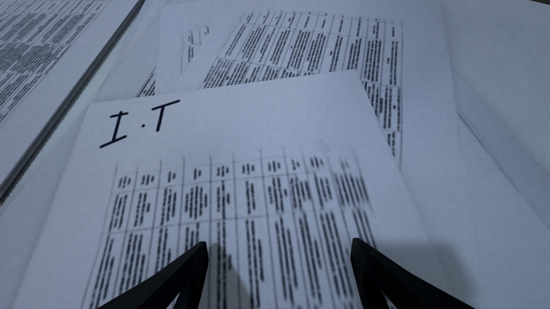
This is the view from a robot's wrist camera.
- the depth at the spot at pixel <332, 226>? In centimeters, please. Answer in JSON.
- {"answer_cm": 11.5}
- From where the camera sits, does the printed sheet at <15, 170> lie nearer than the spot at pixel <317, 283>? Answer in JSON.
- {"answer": false}
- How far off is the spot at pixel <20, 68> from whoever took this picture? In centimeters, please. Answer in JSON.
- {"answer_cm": 20.0}
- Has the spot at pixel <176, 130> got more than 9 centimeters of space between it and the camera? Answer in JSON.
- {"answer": true}
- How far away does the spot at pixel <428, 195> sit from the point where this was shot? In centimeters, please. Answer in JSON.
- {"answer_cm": 12.2}
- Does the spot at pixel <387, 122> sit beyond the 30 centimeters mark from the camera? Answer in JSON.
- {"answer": false}
